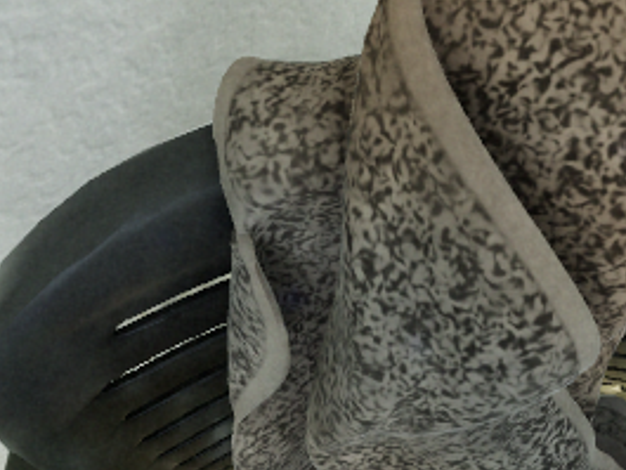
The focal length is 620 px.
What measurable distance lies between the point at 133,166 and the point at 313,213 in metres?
0.049

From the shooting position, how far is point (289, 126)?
0.530ft

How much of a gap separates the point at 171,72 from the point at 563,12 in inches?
9.79

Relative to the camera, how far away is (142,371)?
0.239m

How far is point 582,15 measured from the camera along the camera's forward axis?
0.136 metres

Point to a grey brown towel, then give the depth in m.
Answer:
(594, 76), 0.137 m

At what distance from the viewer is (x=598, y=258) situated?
0.492ft

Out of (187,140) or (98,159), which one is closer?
(187,140)

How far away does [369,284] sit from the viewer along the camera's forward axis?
15.1 centimetres

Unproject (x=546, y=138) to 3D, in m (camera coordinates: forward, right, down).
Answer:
(0.143, 0.056, -0.024)

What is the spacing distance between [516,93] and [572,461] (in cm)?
13.3

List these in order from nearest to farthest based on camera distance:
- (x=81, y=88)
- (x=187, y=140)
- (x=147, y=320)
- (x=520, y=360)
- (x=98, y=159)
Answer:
(x=520, y=360) < (x=187, y=140) < (x=147, y=320) < (x=81, y=88) < (x=98, y=159)

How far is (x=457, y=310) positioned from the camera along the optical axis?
0.460ft

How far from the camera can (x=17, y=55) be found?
28.7 centimetres

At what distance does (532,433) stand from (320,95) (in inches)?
4.76

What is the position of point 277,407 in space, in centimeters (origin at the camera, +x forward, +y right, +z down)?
(22.5, -1.1, 6.1)

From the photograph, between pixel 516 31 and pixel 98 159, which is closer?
pixel 516 31

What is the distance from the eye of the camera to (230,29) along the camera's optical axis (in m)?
0.355
